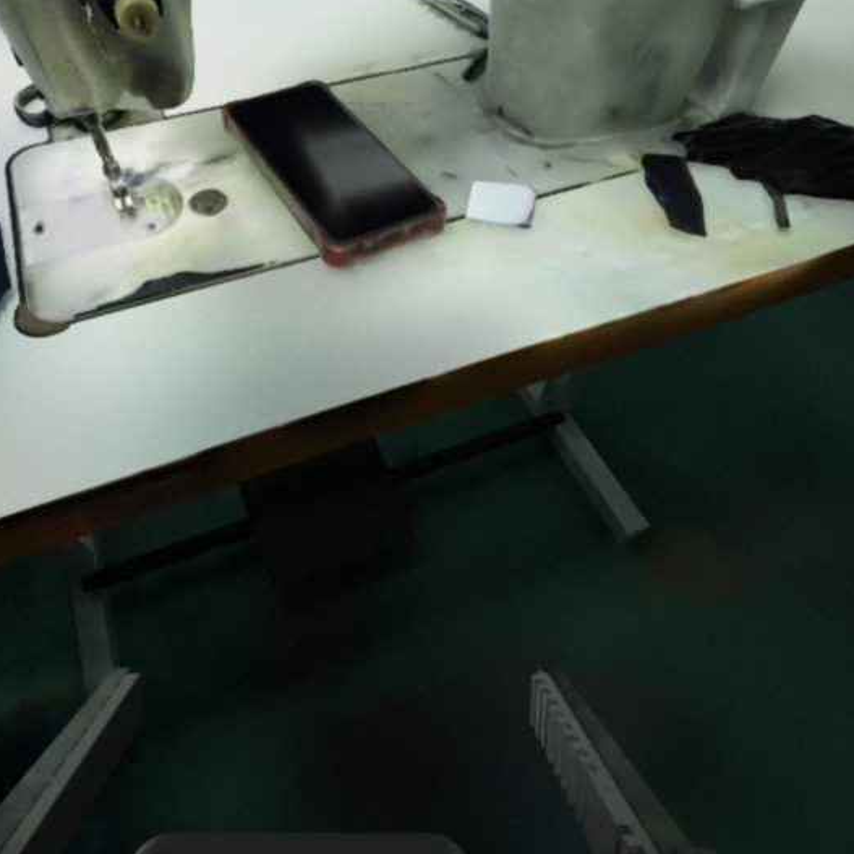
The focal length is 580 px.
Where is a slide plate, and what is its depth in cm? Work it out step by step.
Position in the image: (75, 214)
Endpoints: (21, 238), (108, 217)
Span in the image = √((108 - 21)² + (238 - 217)²) = 89 px
True span ≈ 5.3 cm
Depth = focal length × true span / span in the image = 580 × 5.3 / 89 = 34.5 cm
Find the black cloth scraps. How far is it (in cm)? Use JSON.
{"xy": [765, 159], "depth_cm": 38.2}
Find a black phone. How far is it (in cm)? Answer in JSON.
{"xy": [337, 201], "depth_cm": 35.3}
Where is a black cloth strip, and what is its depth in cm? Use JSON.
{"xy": [673, 200], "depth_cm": 37.0}
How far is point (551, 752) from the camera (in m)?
0.123
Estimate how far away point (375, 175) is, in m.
0.367
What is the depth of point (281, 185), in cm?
36.3
